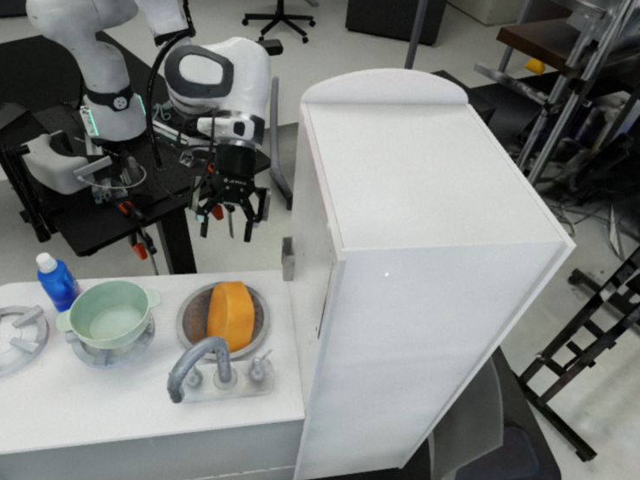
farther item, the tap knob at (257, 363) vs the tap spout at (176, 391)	tap knob
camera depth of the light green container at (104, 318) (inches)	28.7
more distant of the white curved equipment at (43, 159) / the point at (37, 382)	white curved equipment at (43, 159)
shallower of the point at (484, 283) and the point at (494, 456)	point at (484, 283)
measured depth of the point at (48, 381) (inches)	26.8
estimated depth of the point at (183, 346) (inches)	29.3
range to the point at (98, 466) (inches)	28.4
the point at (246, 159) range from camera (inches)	29.7
